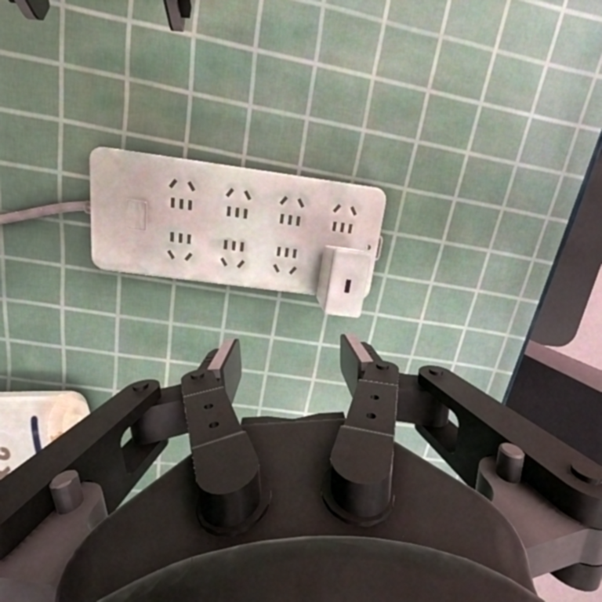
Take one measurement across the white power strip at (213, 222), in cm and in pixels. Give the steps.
Physical size ~ 23.1 cm
Opposite edges: (83, 205), (381, 245)
Size in the image = sqrt((381 - 83)**2 + (245 - 205)**2) = 301 px
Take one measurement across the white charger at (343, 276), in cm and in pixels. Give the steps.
Physical size ~ 4.4 cm
Opposite edges: (338, 314), (348, 248)
Size in the image = sqrt((348 - 338)**2 + (314 - 248)**2) = 67 px
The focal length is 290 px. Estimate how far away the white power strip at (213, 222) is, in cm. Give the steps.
Depth = focal length * physical size / size in the image = 290 * 23.1 / 301 = 22.3 cm
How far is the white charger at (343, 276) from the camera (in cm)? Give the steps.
Depth = focal length * physical size / size in the image = 290 * 4.4 / 67 = 19.0 cm
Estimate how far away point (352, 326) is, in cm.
28.0
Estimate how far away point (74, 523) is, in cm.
6.2
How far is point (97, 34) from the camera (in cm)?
21.6
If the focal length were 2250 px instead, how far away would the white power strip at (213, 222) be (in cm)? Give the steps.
Depth = focal length * physical size / size in the image = 2250 * 23.1 / 301 = 172.7 cm
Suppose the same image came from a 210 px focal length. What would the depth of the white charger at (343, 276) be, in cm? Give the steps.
Depth = focal length * physical size / size in the image = 210 * 4.4 / 67 = 13.8 cm
